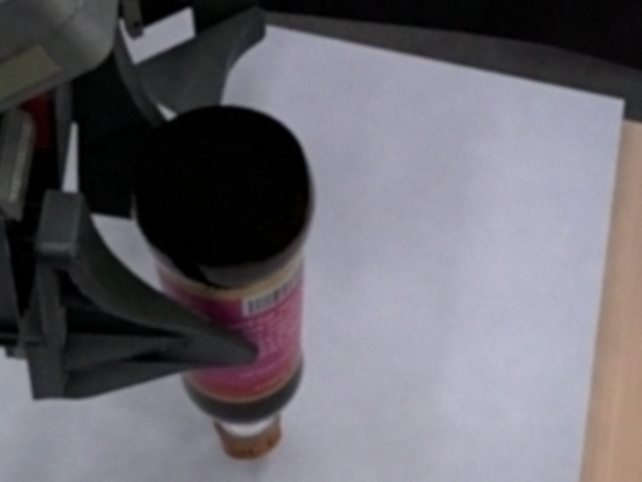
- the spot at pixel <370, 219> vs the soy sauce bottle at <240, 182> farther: the spot at pixel <370, 219>
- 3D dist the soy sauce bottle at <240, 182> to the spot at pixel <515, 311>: 0.349 metres
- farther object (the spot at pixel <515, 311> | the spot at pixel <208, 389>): the spot at pixel <515, 311>
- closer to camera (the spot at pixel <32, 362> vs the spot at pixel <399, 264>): the spot at pixel <32, 362>
